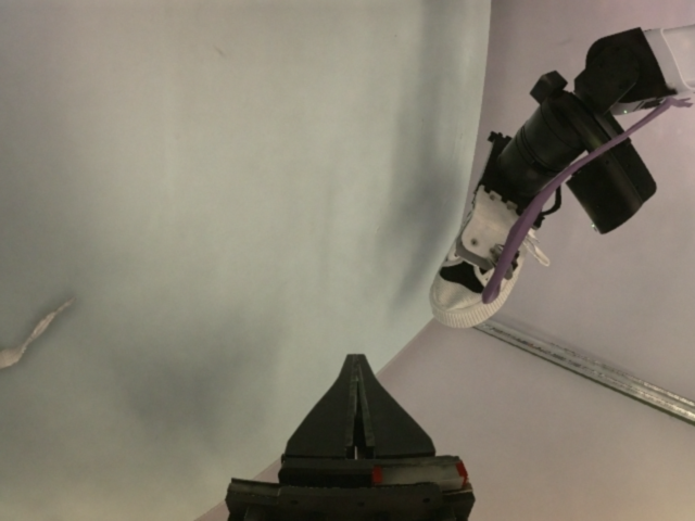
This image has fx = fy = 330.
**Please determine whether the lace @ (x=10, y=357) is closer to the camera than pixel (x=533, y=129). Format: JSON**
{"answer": true}

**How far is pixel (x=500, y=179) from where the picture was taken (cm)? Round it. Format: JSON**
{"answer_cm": 30}

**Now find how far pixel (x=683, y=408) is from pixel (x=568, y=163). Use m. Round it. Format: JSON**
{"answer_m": 0.67}

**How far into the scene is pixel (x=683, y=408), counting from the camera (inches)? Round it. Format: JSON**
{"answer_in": 15}

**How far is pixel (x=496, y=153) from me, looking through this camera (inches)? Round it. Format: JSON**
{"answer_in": 12}

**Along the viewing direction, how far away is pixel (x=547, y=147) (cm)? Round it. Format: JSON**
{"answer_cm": 23}

